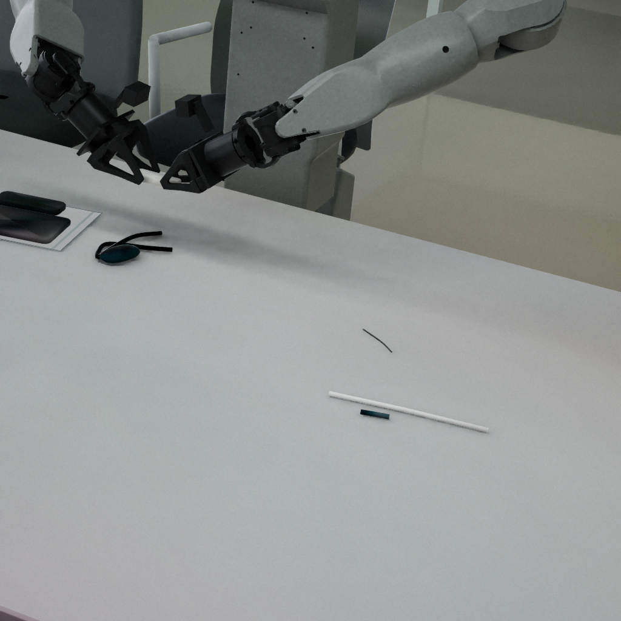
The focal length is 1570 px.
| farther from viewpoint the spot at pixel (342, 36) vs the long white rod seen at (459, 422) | The spot at pixel (342, 36). |
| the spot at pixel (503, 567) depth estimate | 1.76 metres. |
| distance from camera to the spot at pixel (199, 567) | 1.70 metres. |
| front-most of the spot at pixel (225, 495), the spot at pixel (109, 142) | The spot at pixel (225, 495). |
